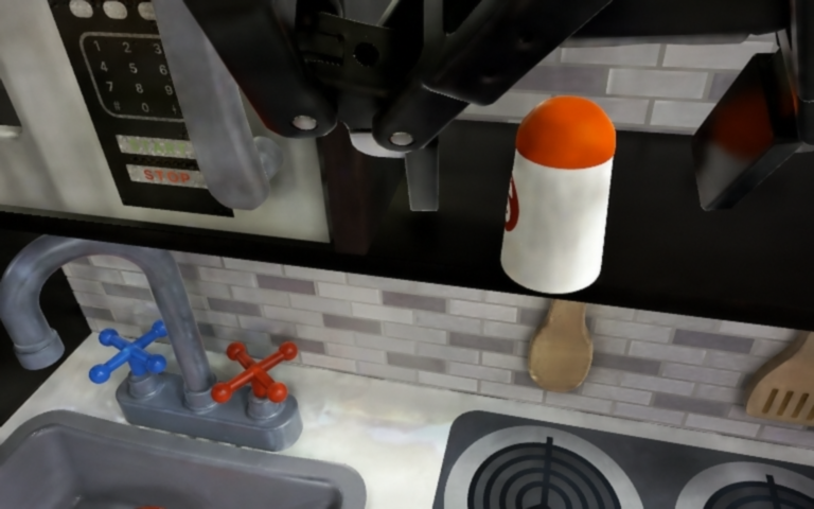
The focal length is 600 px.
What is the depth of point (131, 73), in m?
0.200
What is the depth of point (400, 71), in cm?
11.5
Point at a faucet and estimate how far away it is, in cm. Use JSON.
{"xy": [159, 263], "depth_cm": 33.3}
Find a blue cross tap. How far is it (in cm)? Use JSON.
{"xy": [109, 338], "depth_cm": 40.3}
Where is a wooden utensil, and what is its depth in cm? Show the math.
Position in the image: (571, 352)
Edges: (530, 342), (592, 350)
Span in pixels = sqrt((592 - 530)^2 + (350 - 342)^2) = 63 px
Physical span ≈ 3.7 cm
Distance = focal length * physical span / span in pixels = 600 * 3.7 / 63 = 35.2 cm
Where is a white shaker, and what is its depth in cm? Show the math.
Position in the image: (548, 198)
Edges: (547, 292), (570, 96)
Span in pixels = sqrt((570 - 547)^2 + (292 - 96)^2) = 197 px
Physical span ≈ 6.1 cm
Distance = focal length * physical span / span in pixels = 600 * 6.1 / 197 = 18.6 cm
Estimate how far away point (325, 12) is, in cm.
11.6
